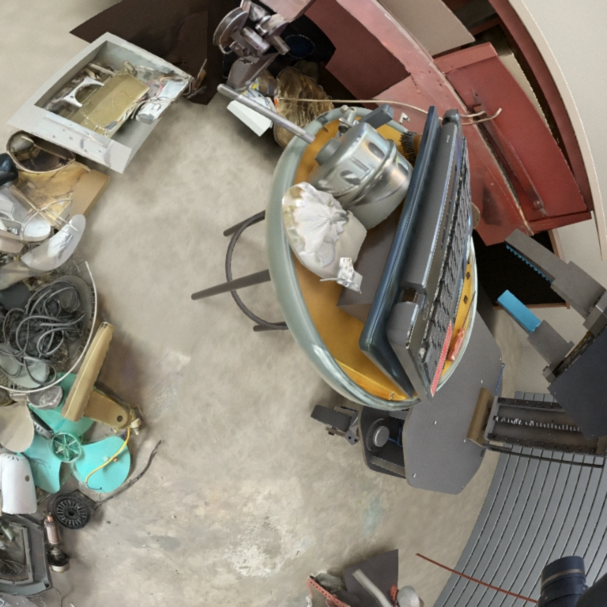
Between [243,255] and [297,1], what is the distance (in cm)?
68.0

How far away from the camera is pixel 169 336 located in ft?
2.345

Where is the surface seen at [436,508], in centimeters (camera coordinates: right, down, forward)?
(81.7, 125.7, 143.9)

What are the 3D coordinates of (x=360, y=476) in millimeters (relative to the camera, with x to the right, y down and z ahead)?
(227, 696, 1067)

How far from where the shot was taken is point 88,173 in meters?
0.555

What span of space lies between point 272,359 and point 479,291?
1524 millimetres

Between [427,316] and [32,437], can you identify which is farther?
[32,437]

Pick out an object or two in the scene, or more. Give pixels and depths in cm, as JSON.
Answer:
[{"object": "crumpled white rag", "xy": [303, 205], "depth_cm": 22.5}, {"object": "dark red metal panel", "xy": [543, 179], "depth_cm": 54.0}, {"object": "laptop", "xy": [416, 309], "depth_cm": 18.6}, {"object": "white motor cover", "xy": [24, 501], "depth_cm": 37.0}, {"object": "motor armature", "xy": [50, 533], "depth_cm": 41.2}]

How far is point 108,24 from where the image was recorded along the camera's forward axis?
43.7 centimetres

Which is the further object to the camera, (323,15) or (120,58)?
(323,15)

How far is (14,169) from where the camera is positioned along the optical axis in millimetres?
402

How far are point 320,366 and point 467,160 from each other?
30.2 cm

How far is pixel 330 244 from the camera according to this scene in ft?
0.740

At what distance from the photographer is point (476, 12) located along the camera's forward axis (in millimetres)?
404

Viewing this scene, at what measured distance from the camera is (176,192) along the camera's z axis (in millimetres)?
735

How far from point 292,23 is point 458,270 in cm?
97.0

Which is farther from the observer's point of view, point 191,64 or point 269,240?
point 191,64

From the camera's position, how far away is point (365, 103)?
1.187m
